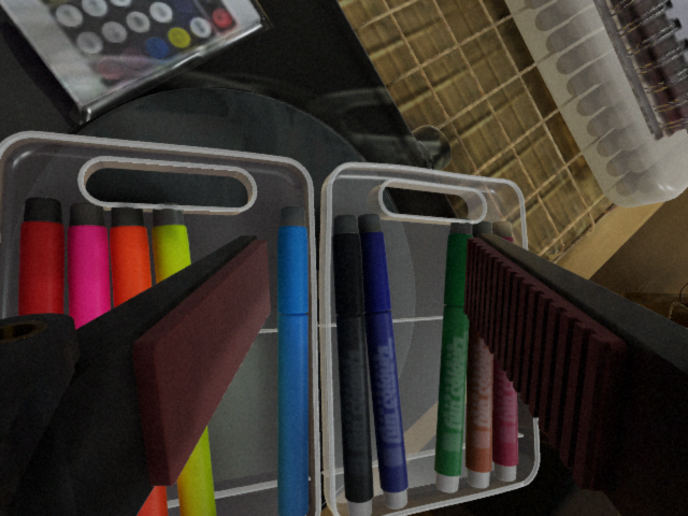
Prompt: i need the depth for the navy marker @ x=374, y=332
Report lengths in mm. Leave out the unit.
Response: 180

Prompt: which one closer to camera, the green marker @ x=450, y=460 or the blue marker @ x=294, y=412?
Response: blue marker

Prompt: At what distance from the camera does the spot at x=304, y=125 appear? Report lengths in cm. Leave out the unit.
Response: 18.8

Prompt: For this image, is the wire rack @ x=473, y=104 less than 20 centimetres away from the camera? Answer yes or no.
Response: no

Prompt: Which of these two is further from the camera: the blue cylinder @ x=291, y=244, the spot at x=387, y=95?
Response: spot at x=387, y=95

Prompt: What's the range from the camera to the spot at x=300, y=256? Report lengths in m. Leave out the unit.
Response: 0.168

